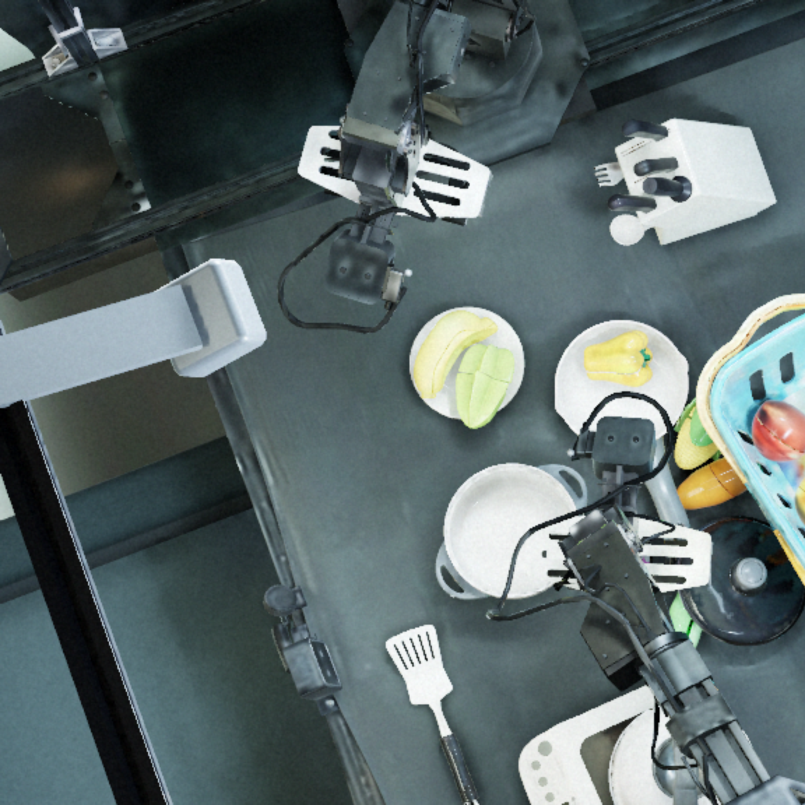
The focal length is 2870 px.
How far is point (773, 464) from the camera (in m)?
2.511
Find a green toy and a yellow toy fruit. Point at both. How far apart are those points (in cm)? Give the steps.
Green toy: at (478, 403), depth: about 248.6 cm
Yellow toy fruit: at (463, 334), depth: about 250.4 cm
Offset across the image: about 6.1 cm
Depth offset = 250.4 - 248.6 = 1.8 cm
Straight-line distance = sqrt(offset across the image^2 + depth offset^2) = sqrt(6.1^2 + 1.8^2) = 6.4 cm
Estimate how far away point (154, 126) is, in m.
2.591
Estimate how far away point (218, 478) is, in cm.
265.9
